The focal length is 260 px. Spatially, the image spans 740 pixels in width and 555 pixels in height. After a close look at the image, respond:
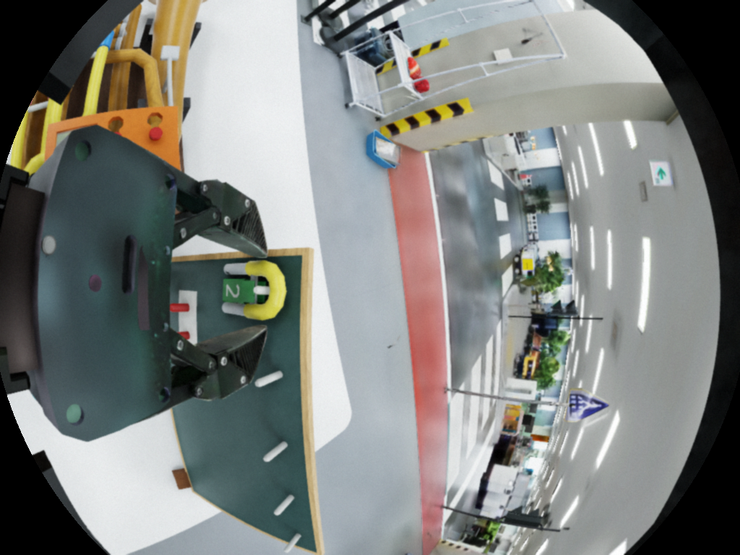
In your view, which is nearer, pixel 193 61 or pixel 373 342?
pixel 193 61

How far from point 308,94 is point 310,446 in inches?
71.99

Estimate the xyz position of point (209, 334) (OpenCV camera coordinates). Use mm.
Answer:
(-157, 55, 220)

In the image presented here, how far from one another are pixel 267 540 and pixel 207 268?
1.902m

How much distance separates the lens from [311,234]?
0.453 meters

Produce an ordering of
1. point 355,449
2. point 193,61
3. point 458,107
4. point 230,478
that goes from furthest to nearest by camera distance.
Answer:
point 355,449, point 458,107, point 193,61, point 230,478

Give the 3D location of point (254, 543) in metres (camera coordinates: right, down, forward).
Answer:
(-0.710, 1.627, 0.901)

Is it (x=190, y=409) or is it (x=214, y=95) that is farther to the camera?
(x=214, y=95)

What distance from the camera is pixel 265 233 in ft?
1.252

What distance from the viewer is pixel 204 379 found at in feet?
0.331

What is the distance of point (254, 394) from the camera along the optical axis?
201 mm

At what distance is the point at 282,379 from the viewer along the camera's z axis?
0.638ft

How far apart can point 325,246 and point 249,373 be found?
1.412 m

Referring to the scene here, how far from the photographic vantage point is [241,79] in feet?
1.053

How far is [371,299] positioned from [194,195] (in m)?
1.763

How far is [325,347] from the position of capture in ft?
1.544

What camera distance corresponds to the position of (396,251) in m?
2.117
